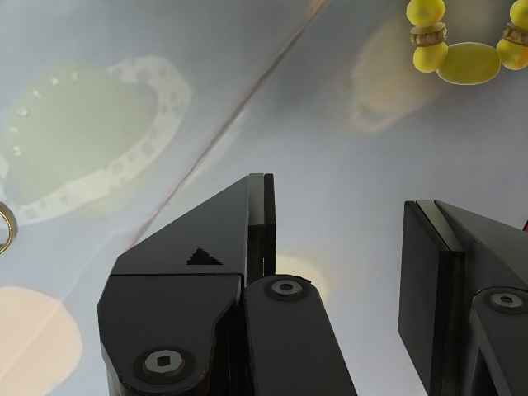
gripper nearer the yellow-green bead bracelet at pixel [471, 58] vs the gold ring at pixel [9, 240] = the yellow-green bead bracelet
fingertips to point [477, 72] = 4 centimetres right, 2 centimetres up, 5 centimetres forward
point [457, 63] left-right relation to gripper = right
fingertips to point [457, 63] along approach axis = 5 centimetres
point [521, 39] lateral displacement from the fingertips = 5 centimetres right
point [521, 39] approach-axis distance ahead of gripper = 5 centimetres
point [457, 63] vertical offset from gripper line, gripper frame = 3 centimetres up
